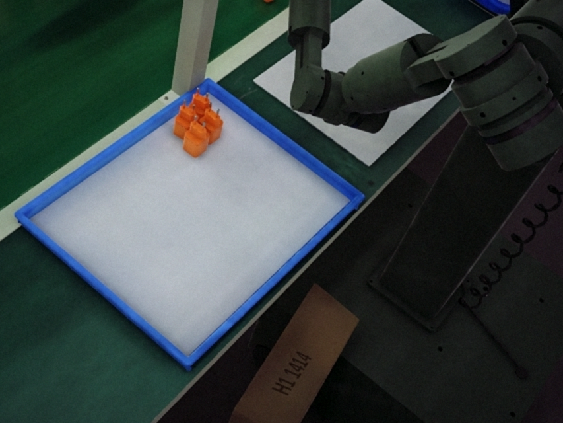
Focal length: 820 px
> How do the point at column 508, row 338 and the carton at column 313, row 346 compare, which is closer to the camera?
the carton at column 313, row 346
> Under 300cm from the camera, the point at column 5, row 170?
yes
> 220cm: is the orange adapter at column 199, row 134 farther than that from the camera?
no
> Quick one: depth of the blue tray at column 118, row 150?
133cm
